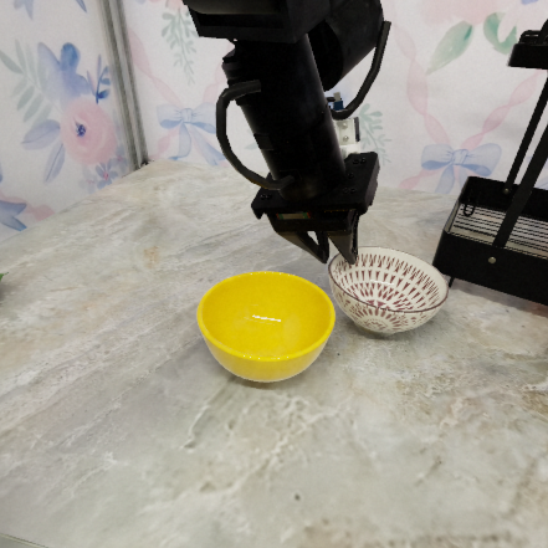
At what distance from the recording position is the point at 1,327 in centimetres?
34.5

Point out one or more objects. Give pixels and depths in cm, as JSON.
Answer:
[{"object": "yellow bowl", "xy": [245, 341], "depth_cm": 32.5}, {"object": "white bowl", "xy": [404, 281], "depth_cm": 37.9}]

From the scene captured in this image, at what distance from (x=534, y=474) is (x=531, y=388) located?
0.086 metres

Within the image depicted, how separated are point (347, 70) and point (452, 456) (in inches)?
11.50

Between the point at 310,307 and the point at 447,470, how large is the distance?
0.531ft

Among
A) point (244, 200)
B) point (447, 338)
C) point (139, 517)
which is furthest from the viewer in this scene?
point (244, 200)

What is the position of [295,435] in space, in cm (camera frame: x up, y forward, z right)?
(-12.0, 25.8, 1.6)

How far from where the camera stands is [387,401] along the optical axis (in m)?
0.284

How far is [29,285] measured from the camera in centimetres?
40.3

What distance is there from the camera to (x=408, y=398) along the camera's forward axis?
0.944ft

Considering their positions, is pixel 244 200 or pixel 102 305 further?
pixel 244 200

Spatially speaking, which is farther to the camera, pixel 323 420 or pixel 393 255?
pixel 393 255

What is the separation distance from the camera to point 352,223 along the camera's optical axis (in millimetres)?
290

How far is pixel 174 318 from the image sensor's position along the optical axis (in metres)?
0.363

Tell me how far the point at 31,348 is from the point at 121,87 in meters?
0.628

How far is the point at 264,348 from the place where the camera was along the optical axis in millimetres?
321

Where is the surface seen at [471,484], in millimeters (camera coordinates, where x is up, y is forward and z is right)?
(-143, 230, 135)

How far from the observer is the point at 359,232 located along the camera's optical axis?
1.795 feet
